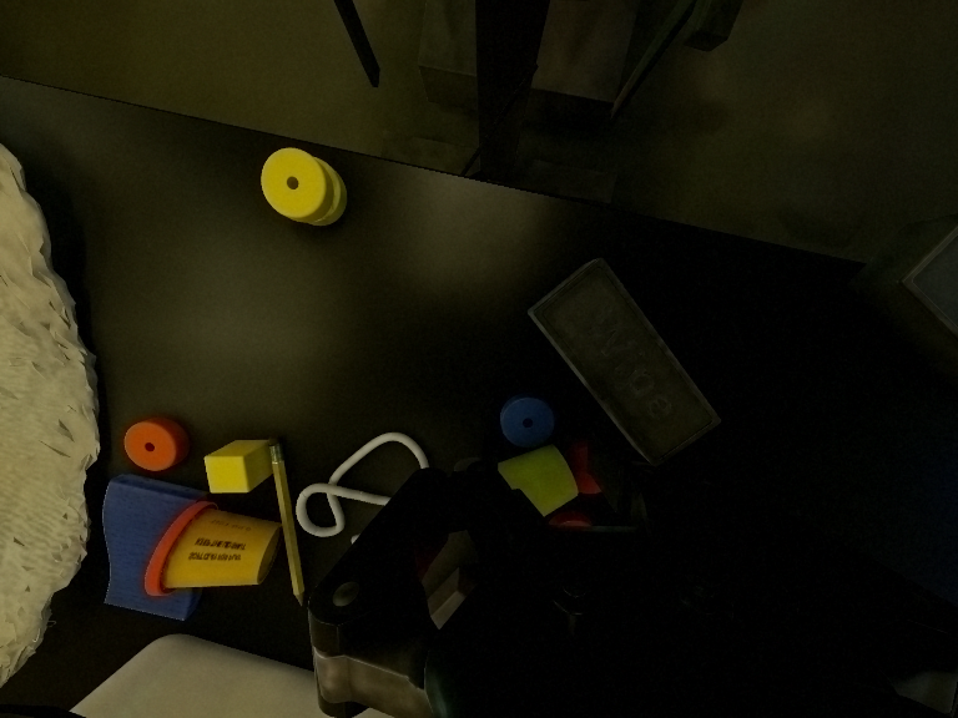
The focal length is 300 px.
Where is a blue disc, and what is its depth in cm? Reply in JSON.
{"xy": [538, 411], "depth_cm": 19.5}
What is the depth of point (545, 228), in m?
0.187
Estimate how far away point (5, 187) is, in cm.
16.3
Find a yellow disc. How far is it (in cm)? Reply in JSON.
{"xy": [290, 188], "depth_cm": 16.4}
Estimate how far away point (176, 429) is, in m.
0.207
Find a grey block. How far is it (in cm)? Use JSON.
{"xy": [583, 324], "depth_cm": 17.1}
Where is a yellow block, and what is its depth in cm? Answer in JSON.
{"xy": [248, 471], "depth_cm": 19.2}
